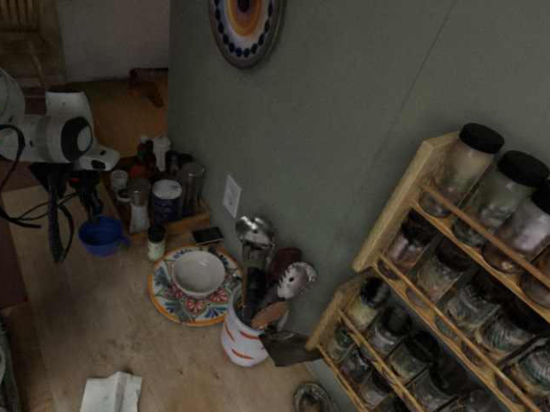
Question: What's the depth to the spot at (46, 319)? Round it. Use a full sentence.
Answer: The spot at (46, 319) lies at roughly 34 inches from the camera.

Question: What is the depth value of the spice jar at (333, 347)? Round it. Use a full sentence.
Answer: Seen from the camera, the spice jar at (333, 347) lies at a depth of 27 inches.

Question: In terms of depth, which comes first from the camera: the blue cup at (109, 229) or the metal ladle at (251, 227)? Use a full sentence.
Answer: In the comparison between the blue cup at (109, 229) and the metal ladle at (251, 227), the closer to the camera is the metal ladle.

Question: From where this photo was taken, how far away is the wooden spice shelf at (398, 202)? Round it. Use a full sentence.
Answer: Seen from the camera, the wooden spice shelf at (398, 202) lies at a depth of 18 inches.

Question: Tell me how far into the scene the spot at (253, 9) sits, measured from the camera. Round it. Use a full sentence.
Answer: Looking through the camera, the spot at (253, 9) is about 28 inches away.

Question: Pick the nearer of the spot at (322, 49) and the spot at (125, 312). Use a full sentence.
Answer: Checking the spot at (322, 49) against the spot at (125, 312), the one with less depth is the spot at (322, 49).

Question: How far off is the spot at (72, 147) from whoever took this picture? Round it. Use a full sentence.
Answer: The photo places the spot at (72, 147) at a depth of 28 inches.

